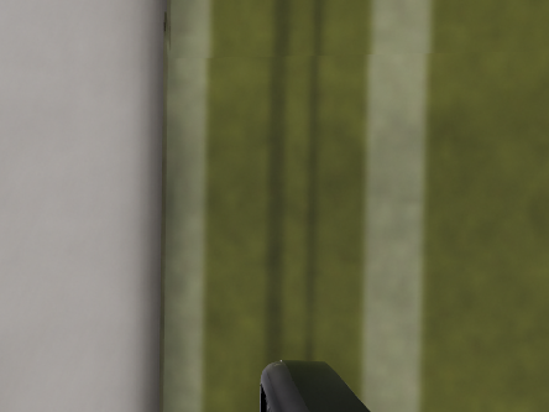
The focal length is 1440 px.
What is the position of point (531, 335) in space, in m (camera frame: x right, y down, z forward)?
(0.029, 0.015, 0.164)

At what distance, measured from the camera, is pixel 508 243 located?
0.164m

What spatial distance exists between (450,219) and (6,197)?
56mm

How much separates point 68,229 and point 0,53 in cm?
2.4

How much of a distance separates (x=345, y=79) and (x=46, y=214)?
1.65 inches

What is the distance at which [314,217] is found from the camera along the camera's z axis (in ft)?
0.555

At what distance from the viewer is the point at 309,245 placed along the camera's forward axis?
6.67 inches

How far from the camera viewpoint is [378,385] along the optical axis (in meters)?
0.168

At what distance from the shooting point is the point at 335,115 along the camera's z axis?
0.554 ft

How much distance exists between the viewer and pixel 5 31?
0.181m

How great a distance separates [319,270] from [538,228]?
0.083ft

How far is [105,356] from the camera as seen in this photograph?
179mm

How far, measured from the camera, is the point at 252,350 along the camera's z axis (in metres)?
0.171

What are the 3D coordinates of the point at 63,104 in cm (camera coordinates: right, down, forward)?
(-2.7, -1.3, 18.0)

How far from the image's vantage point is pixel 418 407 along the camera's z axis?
167mm

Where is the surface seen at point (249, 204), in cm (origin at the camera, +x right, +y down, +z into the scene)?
(-0.3, 0.0, 17.1)
